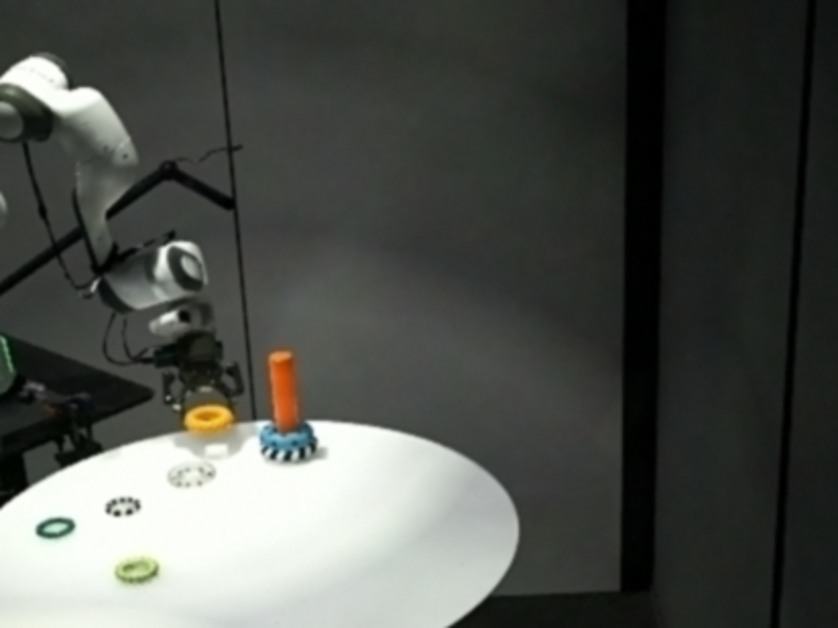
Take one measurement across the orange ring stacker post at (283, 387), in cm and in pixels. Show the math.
Real size ≈ 15.6 cm
Edge pixels: (280, 351), (287, 434)
Apparent size = √((287 - 280)² + (434 - 351)²) = 83 px
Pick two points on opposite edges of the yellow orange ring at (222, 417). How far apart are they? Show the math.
Real size ≈ 8.7 cm
Edge pixels: (185, 419), (233, 419)
Apparent size = 233 - 185 = 48 px
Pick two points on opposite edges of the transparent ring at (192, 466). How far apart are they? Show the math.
Real size ≈ 8.4 cm
Edge pixels: (167, 475), (215, 475)
Apparent size = 215 - 167 = 48 px
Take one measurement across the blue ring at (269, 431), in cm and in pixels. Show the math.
Real size ≈ 9.5 cm
Edge pixels: (260, 433), (313, 433)
Apparent size = 313 - 260 = 53 px
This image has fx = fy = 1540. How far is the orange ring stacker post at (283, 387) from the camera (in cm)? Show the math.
Depth = focal length × real size / apparent size = 1540 × 15.6 / 83 = 289.4 cm
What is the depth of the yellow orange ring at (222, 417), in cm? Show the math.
Depth = focal length × real size / apparent size = 1540 × 8.7 / 48 = 279.1 cm
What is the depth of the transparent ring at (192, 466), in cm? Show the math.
Depth = focal length × real size / apparent size = 1540 × 8.4 / 48 = 269.5 cm
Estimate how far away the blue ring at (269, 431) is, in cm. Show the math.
Depth = focal length × real size / apparent size = 1540 × 9.5 / 53 = 276.0 cm
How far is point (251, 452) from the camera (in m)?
2.846
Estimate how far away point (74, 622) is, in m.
2.322
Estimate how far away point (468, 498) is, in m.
2.640
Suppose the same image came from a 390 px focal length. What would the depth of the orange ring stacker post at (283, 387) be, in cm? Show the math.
Depth = focal length × real size / apparent size = 390 × 15.6 / 83 = 73.3 cm
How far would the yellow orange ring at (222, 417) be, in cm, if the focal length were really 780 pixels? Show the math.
Depth = focal length × real size / apparent size = 780 × 8.7 / 48 = 141.4 cm
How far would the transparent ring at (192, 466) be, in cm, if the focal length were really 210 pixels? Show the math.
Depth = focal length × real size / apparent size = 210 × 8.4 / 48 = 36.8 cm
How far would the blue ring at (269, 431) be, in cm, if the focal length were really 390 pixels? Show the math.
Depth = focal length × real size / apparent size = 390 × 9.5 / 53 = 69.9 cm
